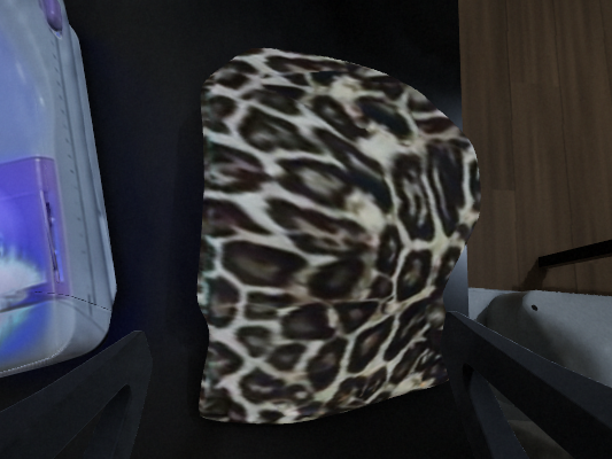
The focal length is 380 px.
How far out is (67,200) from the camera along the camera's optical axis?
214 mm

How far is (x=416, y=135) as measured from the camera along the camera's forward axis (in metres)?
0.218

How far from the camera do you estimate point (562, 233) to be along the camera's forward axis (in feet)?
3.433

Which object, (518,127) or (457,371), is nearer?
(457,371)

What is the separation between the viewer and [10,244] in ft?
0.630

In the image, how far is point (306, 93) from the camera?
0.237 metres

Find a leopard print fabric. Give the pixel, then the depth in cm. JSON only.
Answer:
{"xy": [300, 277], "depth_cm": 20.4}

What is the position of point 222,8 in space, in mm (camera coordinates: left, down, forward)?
(70, -184, 314)

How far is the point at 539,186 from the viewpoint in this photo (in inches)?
42.36

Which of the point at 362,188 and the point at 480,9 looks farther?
the point at 480,9

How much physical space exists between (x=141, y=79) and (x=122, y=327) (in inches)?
7.49

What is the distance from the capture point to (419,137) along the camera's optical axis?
0.714 ft

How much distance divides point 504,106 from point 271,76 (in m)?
1.107

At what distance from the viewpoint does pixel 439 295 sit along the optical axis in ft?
0.718

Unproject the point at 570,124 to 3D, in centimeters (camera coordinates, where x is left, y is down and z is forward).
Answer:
(-77.7, -30.9, 112.2)

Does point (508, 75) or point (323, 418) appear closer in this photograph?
point (323, 418)

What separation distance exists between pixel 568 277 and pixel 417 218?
3.420 ft

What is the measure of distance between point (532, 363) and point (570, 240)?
3.869ft
